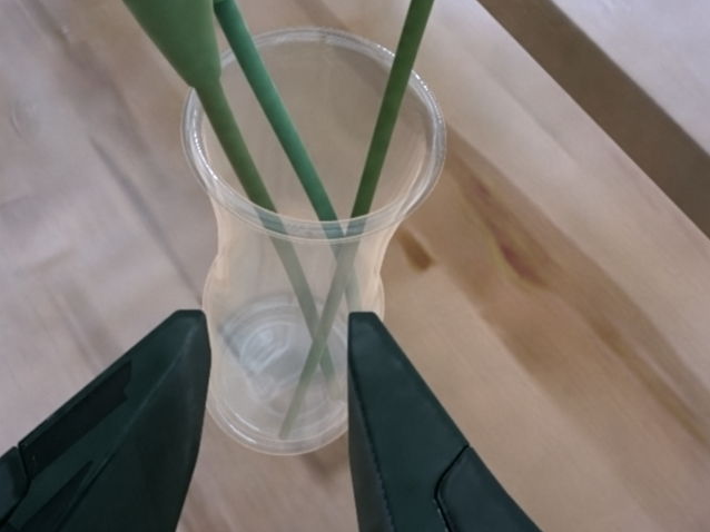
Depth to the spot at pixel <217, 94>, please. Tell me briefly.
About 0.108 m.
How far off is the spot at pixel <683, 101> from whoever took this picture? Tell me briefly.
Approximately 0.119 m.
The spot at pixel <0, 361> and the spot at pixel <480, 150>: which is further from the camera? Tell me briefly.
That would be the spot at pixel <480, 150>.
Next: the spot at pixel <445, 453> or the spot at pixel <25, 292>, which is closer to the camera? Tell me briefly.
The spot at pixel <445, 453> is nearer.
Find the real distance, not the image one, between the spot at pixel <25, 292> and the spot at pixel <229, 37>. Tell me briefly.
Somewhere around 0.167 m.
Would the spot at pixel <229, 37> be more than 0.2 m from the camera in this shot? (yes/no)
no
